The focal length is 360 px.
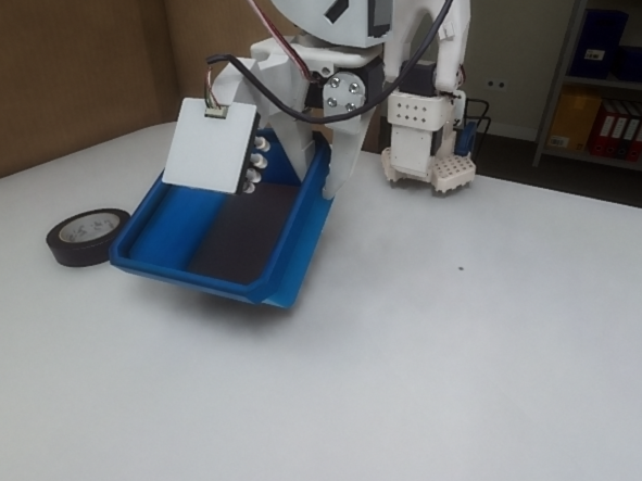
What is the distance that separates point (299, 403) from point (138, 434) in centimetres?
8.2

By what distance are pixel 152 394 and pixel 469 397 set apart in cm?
18.1

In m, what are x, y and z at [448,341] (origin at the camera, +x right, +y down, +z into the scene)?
(0.090, 0.064, 0.242)

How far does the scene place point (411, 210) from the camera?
0.37 m

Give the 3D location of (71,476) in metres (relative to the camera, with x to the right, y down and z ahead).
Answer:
(-0.111, 0.107, 0.208)

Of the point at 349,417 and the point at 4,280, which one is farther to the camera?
the point at 4,280

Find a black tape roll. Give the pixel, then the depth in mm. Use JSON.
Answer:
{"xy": [68, 257], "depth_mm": 324}

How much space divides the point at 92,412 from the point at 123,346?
0.135 ft

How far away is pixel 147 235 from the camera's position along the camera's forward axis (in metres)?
0.26

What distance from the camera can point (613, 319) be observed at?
241 mm

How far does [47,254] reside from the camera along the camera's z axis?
1.136 ft

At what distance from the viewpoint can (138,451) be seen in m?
0.21

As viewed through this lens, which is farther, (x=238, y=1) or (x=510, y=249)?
(x=238, y=1)

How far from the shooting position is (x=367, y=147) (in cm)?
49.6

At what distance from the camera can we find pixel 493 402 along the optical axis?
20.8 centimetres

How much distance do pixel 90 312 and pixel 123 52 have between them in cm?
39.1

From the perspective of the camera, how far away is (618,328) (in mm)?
235

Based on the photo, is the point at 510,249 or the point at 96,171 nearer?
the point at 510,249
